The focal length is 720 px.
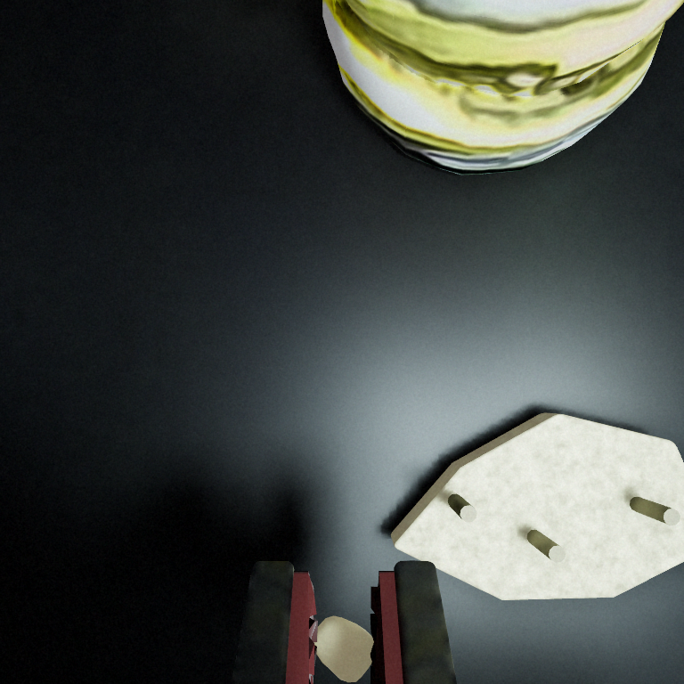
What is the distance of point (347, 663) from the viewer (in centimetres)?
9.8

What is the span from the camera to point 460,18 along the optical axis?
0.357 ft

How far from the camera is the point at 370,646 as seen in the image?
9.9cm

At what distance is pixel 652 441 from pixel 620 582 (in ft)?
0.09

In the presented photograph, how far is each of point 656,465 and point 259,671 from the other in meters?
0.09

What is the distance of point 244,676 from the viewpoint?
0.264 ft

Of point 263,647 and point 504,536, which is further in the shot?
point 504,536

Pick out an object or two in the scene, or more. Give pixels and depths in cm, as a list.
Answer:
- small single tooth crown (338, 647): 9.8 cm
- pegged hexagonal block (571, 502): 14.1 cm

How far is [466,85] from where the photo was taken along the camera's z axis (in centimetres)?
12.5

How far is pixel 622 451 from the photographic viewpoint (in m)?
0.14

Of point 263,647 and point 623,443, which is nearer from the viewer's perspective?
point 263,647

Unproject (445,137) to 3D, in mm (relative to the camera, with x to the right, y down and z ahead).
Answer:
(20, -39, 138)

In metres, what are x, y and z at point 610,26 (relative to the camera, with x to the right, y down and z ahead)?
(0.041, -0.049, 0.111)

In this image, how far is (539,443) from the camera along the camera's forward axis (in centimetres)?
14.2

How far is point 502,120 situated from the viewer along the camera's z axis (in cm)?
13.2

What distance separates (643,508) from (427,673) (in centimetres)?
7.1

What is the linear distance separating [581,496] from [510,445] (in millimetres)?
17

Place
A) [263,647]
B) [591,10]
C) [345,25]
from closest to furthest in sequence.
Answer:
[263,647]
[591,10]
[345,25]
